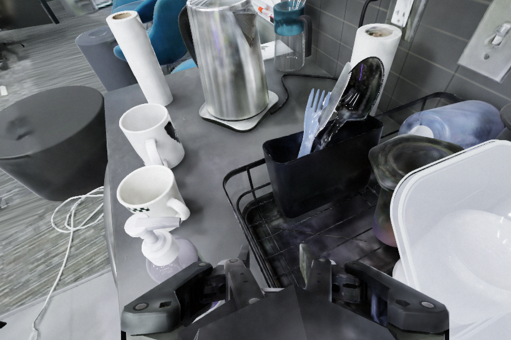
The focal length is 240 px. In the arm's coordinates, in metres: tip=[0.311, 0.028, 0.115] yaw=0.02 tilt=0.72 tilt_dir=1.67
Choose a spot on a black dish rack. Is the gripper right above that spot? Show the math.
Black dish rack: pixel (246, 225)
Where the gripper would land: (279, 293)
Gap right in the image ≈ -0.039 m
Gap up in the image ≈ 0.075 m
Image right, in the arm's axes = (cos(yaw), sin(yaw)) = (cos(0.02), sin(0.02)) = (1.000, 0.020)
Image up, in the arm's axes = (-sin(yaw), cos(yaw)) = (-0.020, 1.000)
Move = gap right × image right + gap up × image up = -0.039 × (1.000, 0.020) + 0.075 × (-0.020, 1.000) = (-0.041, 0.074) m
Target = tip + move = (0.311, 0.028) + (-0.041, 0.074) = (0.270, 0.102) m
Length of the move = √((-0.041)² + 0.074²) = 0.085 m
Lined up (within 0.02 m)? 0.085 ≥ 0.02, so no
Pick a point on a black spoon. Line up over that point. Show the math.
Black spoon: pixel (361, 101)
Where the gripper would land: (279, 293)
Gap right in the image ≈ 0.114 m
Gap up in the image ≈ 0.187 m
Image right, in the arm's axes = (cos(yaw), sin(yaw)) = (cos(0.02), sin(0.02)) = (1.000, 0.020)
Image up, in the arm's axes = (-sin(yaw), cos(yaw)) = (-0.020, 1.000)
Move = gap right × image right + gap up × image up = 0.114 × (1.000, 0.020) + 0.187 × (-0.020, 1.000) = (0.110, 0.189) m
Target = tip + move = (0.311, 0.028) + (0.110, 0.189) = (0.421, 0.217) m
Length of the move = √(0.110² + 0.189²) = 0.219 m
Lined up already (within 0.02 m)? 0.219 ≥ 0.02, so no
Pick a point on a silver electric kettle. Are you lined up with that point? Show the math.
Silver electric kettle: pixel (229, 68)
Where the gripper would land: (279, 293)
Gap right in the image ≈ -0.078 m
Gap up in the image ≈ 0.386 m
Image right, in the arm's axes = (cos(yaw), sin(yaw)) = (cos(0.02), sin(0.02)) = (1.000, 0.020)
Image up, in the arm's axes = (-sin(yaw), cos(yaw)) = (-0.020, 1.000)
Move = gap right × image right + gap up × image up = -0.078 × (1.000, 0.020) + 0.386 × (-0.020, 1.000) = (-0.086, 0.384) m
Target = tip + move = (0.311, 0.028) + (-0.086, 0.384) = (0.225, 0.412) m
Length of the move = √((-0.086)² + 0.384²) = 0.394 m
Lined up (within 0.02 m)? 0.394 ≥ 0.02, so no
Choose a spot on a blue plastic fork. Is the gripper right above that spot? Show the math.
Blue plastic fork: pixel (313, 124)
Where the gripper would land: (279, 293)
Gap right in the image ≈ 0.058 m
Gap up in the image ≈ 0.187 m
Image right, in the arm's axes = (cos(yaw), sin(yaw)) = (cos(0.02), sin(0.02)) = (1.000, 0.020)
Image up, in the arm's axes = (-sin(yaw), cos(yaw)) = (-0.020, 1.000)
Move = gap right × image right + gap up × image up = 0.058 × (1.000, 0.020) + 0.187 × (-0.020, 1.000) = (0.054, 0.188) m
Target = tip + move = (0.311, 0.028) + (0.054, 0.188) = (0.365, 0.216) m
Length of the move = √(0.054² + 0.188²) = 0.196 m
Lined up (within 0.02 m)? 0.196 ≥ 0.02, so no
